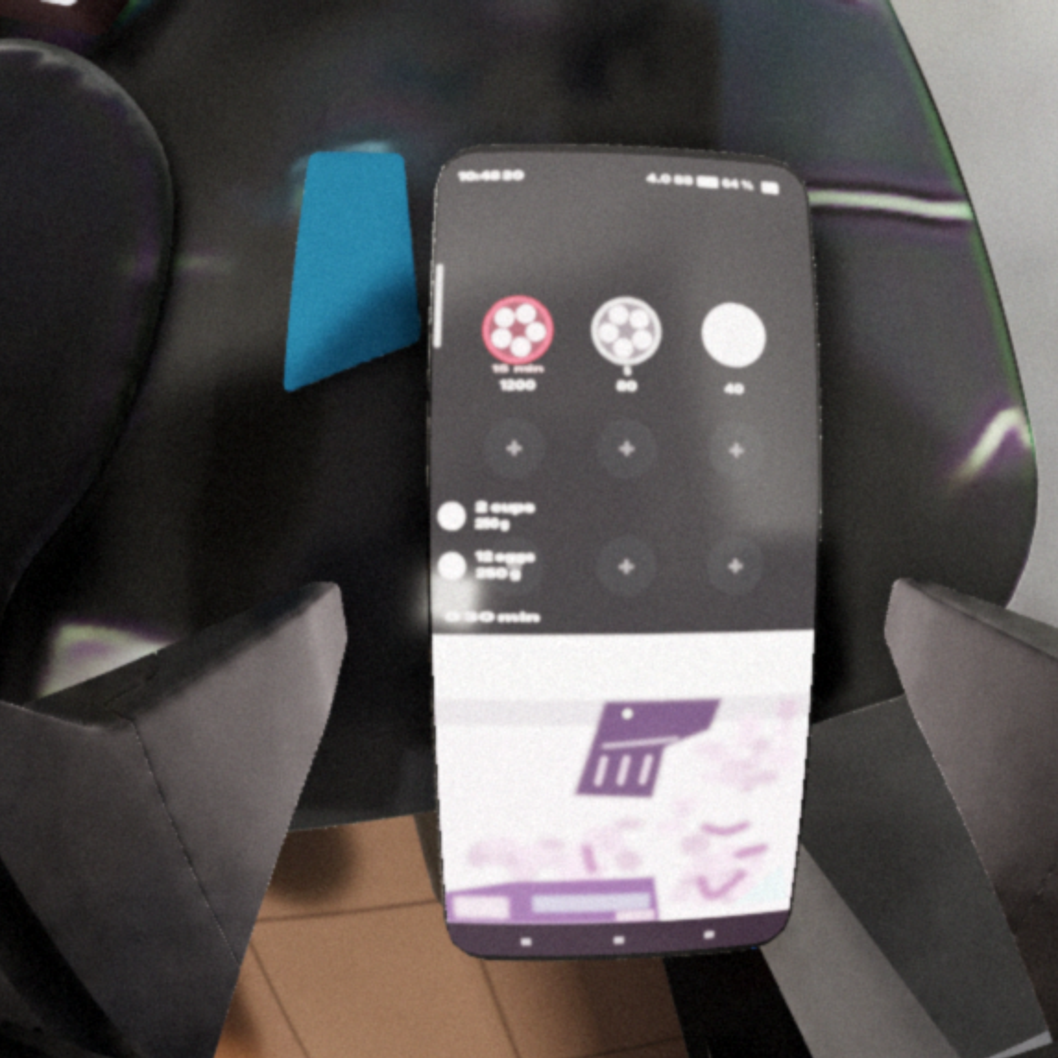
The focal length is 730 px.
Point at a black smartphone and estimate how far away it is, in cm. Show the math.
Pixel: (697, 390)
Opposite edges: (426, 553), (819, 553)
Apparent span = 819 - 426 = 393 px
Actual span ≈ 7.1 cm
Distance = focal length * actual span / apparent span = 730 * 7.1 / 393 = 13.2 cm
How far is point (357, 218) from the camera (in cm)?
13.0
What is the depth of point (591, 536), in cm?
12.8
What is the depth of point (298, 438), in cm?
13.4
